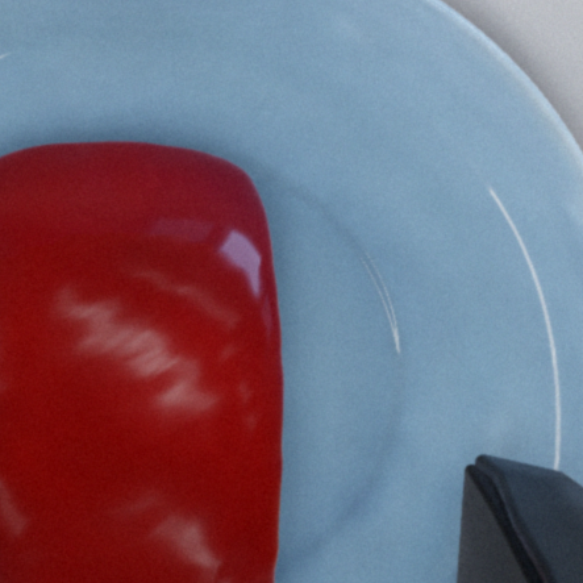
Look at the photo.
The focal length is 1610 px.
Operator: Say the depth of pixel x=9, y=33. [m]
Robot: 0.151 m
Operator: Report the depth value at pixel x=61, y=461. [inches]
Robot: 5.3 in
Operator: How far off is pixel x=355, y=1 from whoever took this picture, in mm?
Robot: 150 mm
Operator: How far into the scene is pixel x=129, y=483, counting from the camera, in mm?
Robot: 137 mm
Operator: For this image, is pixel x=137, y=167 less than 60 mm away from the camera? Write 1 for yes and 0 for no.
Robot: 0
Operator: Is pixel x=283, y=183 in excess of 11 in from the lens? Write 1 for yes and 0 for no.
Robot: 0
